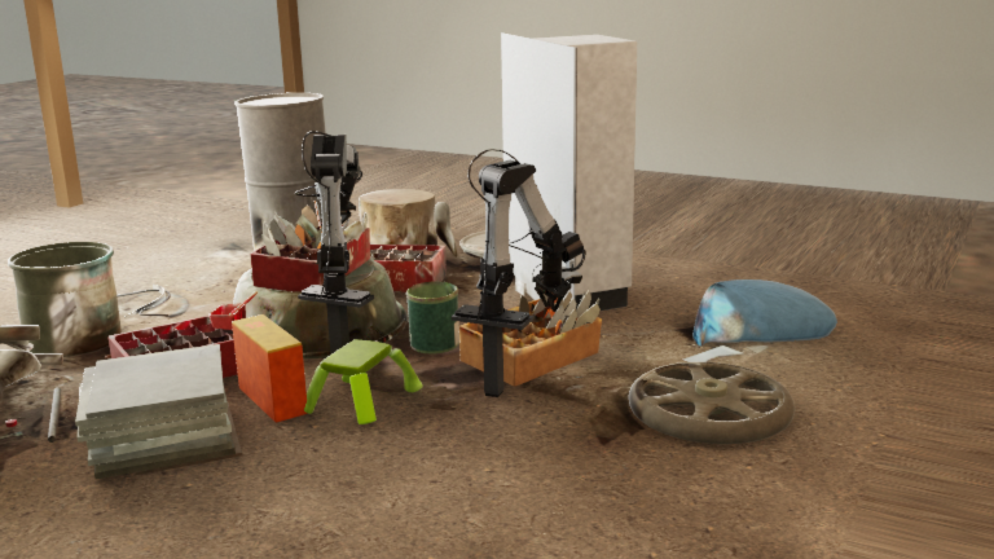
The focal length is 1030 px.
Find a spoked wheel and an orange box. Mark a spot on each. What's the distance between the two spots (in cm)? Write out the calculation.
Spoked wheel: pixel (708, 391), depth ≈ 270.2 cm
Orange box: pixel (275, 395), depth ≈ 271.4 cm
Difference across the image ≈ 114.1 cm
Depth difference = 271.4 − 270.2 = 1.2 cm
Straight-line distance = √(difference across the image² + depth difference²) = √(114.1² + 1.2²) = 114.1 cm
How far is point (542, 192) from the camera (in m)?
3.348
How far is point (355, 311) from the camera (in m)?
3.204
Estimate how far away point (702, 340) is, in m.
3.176
